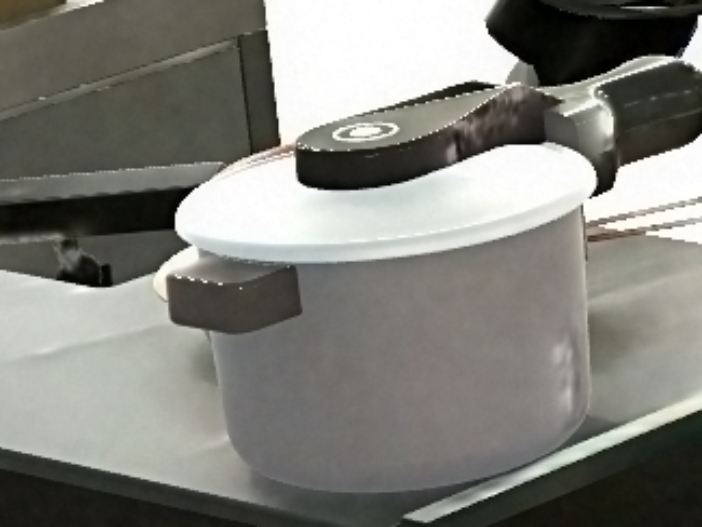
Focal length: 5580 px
Input: what is distance of pixel 452,277 to the camera
Output: The camera is separated from pixel 452,277 by 1.75 m.
Input: In this image, is pixel 567,46 over 1 m away from the camera? (Y/N)
Output: Y
Input: From this vantage point, how far off is pixel 517,42?
Output: The range from the camera to pixel 517,42 is 2.23 m.
Input: Can you tell how far pixel 104,122 is from the camera?
Output: The depth of pixel 104,122 is 3.34 m.
Input: What's the range from the camera to pixel 677,35?
Output: From the lens, pixel 677,35 is about 2.23 m away.
